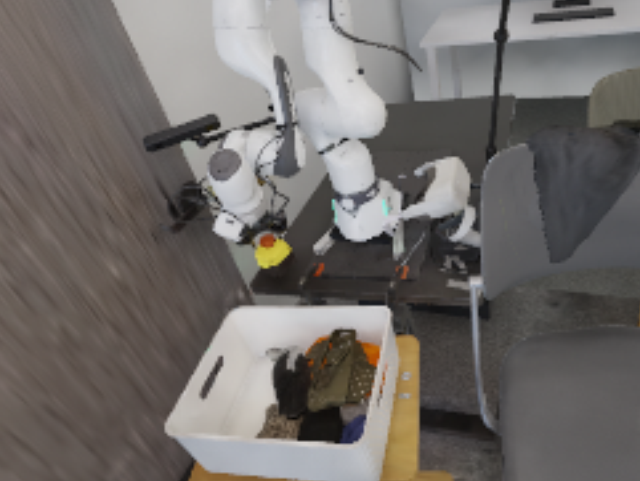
[request] Can you tell whether the white plastic storage bin at x=211, y=423 is broader than 0.73 m? Answer yes or no.
[reply] No
[request] Based on this photo, what's the distance between the white plastic storage bin at x=211, y=423 and the olive polka dot cloth at x=333, y=376? In meters, please.
[reply] 0.287 m
[request] How far does the white plastic storage bin at x=211, y=423 lie from the point of view of this shot? In meters, please.
[reply] 0.947 m
